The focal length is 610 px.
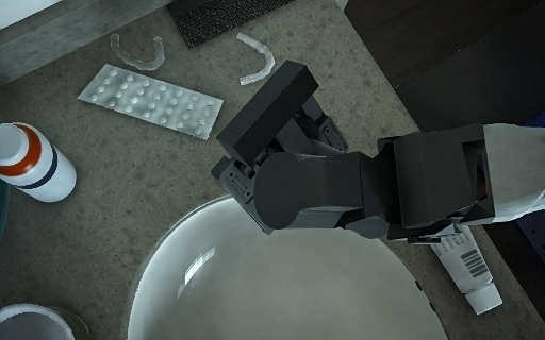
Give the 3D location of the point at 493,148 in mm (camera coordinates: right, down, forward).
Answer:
(152, -15, 420)

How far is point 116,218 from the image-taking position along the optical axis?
66.9 centimetres

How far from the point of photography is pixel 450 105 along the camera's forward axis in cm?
86.3

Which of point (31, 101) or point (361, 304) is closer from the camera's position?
point (31, 101)

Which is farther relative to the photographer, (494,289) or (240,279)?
(240,279)

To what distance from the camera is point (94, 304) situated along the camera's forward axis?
0.649 metres

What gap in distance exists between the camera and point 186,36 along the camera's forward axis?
71.6cm

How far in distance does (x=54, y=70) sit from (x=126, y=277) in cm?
24.9

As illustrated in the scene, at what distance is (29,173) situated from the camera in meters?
0.540

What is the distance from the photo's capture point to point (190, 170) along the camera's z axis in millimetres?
688

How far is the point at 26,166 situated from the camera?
0.535 meters

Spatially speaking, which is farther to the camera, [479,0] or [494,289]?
[479,0]

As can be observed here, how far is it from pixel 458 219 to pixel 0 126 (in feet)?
1.237

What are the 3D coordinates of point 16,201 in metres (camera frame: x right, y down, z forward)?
(-0.277, 0.034, 0.662)

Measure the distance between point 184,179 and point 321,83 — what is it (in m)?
0.197

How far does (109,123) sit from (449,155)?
404mm

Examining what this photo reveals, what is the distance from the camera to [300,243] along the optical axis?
0.778 metres
